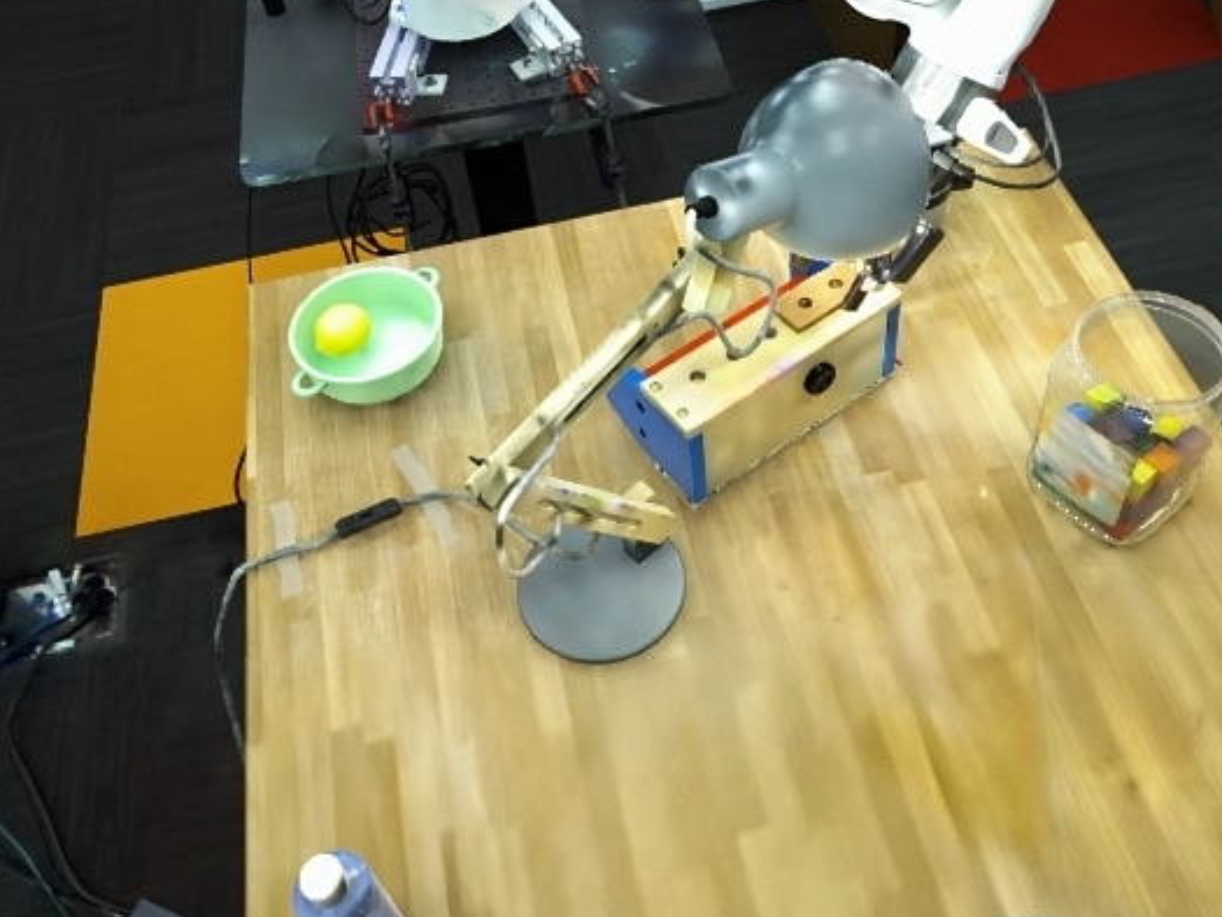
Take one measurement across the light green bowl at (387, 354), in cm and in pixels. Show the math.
Actual size ≈ 15.7 cm
Endpoints: (289, 335), (442, 335)
Size in pixels = 442 - 289 = 153 px
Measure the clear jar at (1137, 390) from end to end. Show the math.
Actual size ≈ 21.2 cm
Endpoints: (1078, 525), (1179, 298)
Size in pixels = sqrt((1179 - 1078)^2 + (525 - 298)^2) = 248 px
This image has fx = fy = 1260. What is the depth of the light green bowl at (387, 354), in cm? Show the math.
Distance from the camera = focal length * actual size / size in pixels = 1260 * 15.7 / 153 = 129.3 cm
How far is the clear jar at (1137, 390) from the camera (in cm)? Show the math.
Distance from the camera = focal length * actual size / size in pixels = 1260 * 21.2 / 248 = 107.7 cm
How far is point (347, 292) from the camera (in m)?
1.326
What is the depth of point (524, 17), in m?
1.597
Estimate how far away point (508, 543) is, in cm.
114.5
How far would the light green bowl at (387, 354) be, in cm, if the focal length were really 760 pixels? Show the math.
Distance from the camera = focal length * actual size / size in pixels = 760 * 15.7 / 153 = 78.0 cm
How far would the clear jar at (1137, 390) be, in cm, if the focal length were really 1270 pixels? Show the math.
Distance from the camera = focal length * actual size / size in pixels = 1270 * 21.2 / 248 = 108.6 cm
